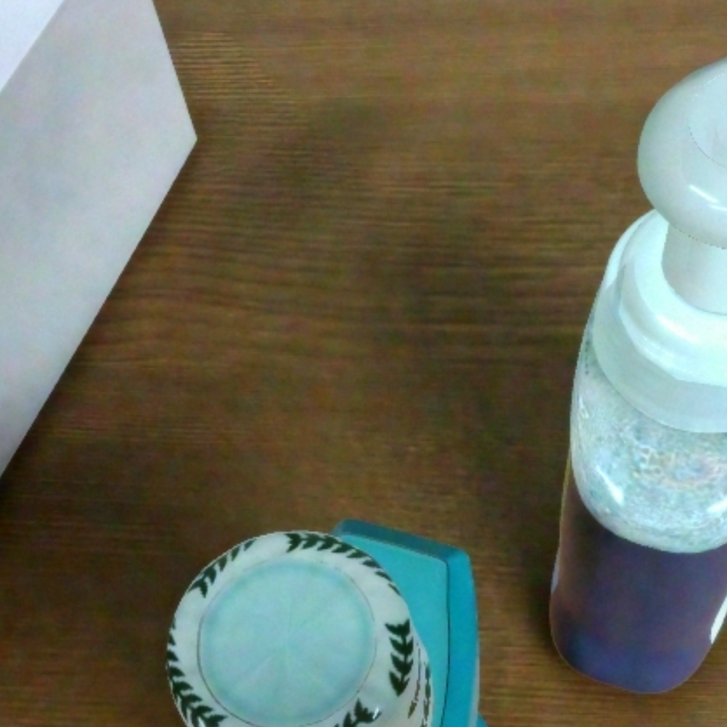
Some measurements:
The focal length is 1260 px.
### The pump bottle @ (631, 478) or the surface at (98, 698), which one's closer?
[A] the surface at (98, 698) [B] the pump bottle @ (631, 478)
[B] the pump bottle @ (631, 478)

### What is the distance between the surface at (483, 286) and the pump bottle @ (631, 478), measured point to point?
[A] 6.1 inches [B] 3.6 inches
[A] 6.1 inches

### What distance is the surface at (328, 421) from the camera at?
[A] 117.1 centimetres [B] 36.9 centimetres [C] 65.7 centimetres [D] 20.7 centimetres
[B] 36.9 centimetres

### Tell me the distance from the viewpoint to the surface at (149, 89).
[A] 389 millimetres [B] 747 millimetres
[A] 389 millimetres

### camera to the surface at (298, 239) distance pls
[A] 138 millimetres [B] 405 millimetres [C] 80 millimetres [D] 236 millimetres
[B] 405 millimetres

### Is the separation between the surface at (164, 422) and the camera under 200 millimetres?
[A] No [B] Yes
[A] No

